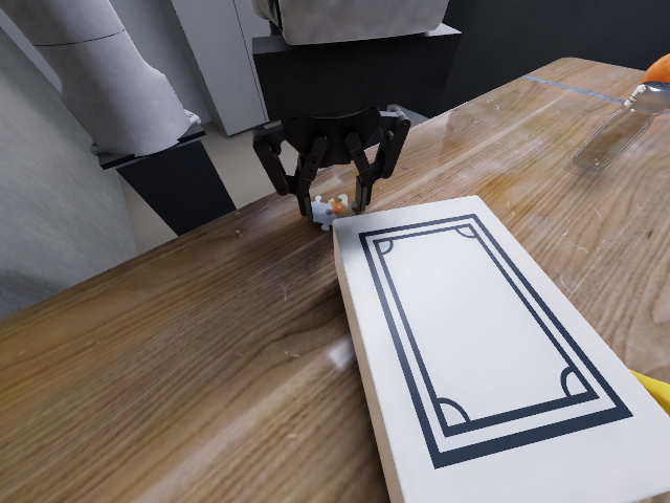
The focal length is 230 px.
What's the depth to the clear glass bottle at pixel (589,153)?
288 millimetres from the camera.

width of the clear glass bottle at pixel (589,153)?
About 43 millimetres, judging by the image.

